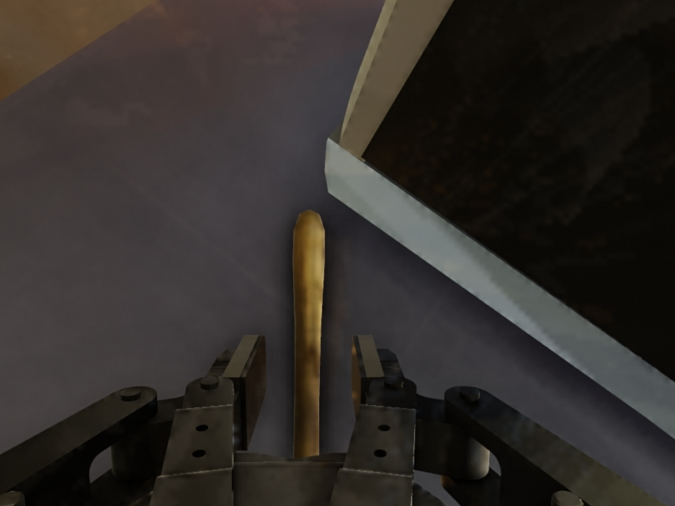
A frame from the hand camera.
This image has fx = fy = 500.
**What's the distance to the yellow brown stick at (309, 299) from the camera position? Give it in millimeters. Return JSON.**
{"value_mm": 196}

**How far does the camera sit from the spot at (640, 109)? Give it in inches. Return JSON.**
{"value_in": 4}

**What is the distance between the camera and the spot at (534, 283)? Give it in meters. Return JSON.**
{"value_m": 0.17}

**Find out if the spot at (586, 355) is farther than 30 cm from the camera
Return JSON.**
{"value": false}

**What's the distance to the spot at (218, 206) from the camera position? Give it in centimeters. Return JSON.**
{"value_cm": 21}

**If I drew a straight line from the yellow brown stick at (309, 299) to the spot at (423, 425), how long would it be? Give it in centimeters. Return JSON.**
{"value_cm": 8}

